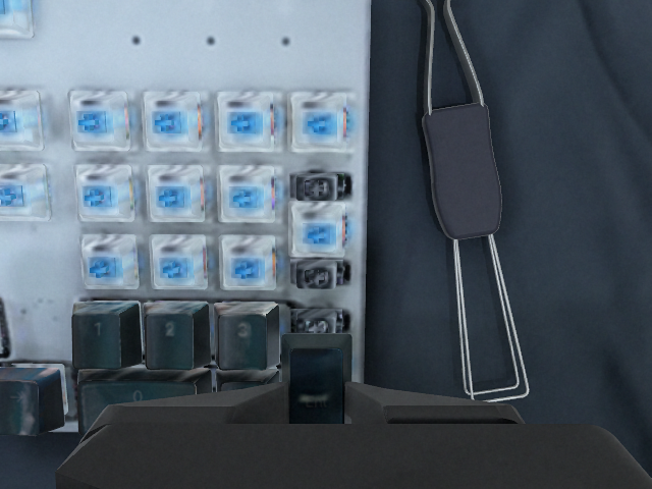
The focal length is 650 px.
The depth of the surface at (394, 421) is 86 millimeters.
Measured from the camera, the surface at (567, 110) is 194 millimeters away.
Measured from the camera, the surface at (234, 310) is 172 millimeters away.
